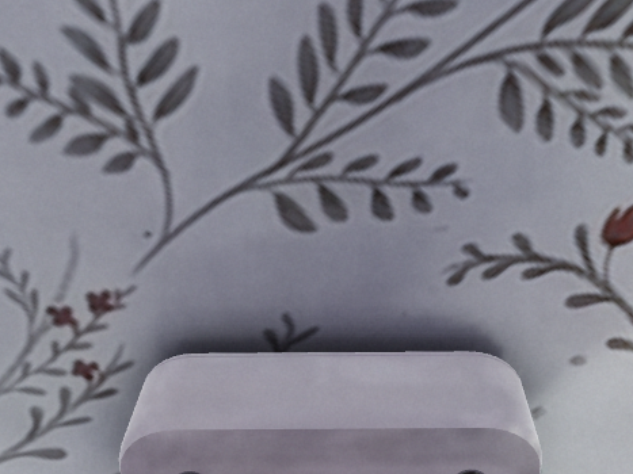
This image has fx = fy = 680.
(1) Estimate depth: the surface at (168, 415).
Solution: about 0.089 m
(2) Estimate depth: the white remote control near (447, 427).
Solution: about 0.086 m
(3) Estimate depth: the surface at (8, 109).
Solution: about 0.086 m
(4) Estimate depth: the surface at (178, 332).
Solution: about 0.103 m
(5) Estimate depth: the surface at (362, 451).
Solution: about 0.088 m
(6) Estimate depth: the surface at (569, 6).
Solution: about 0.076 m
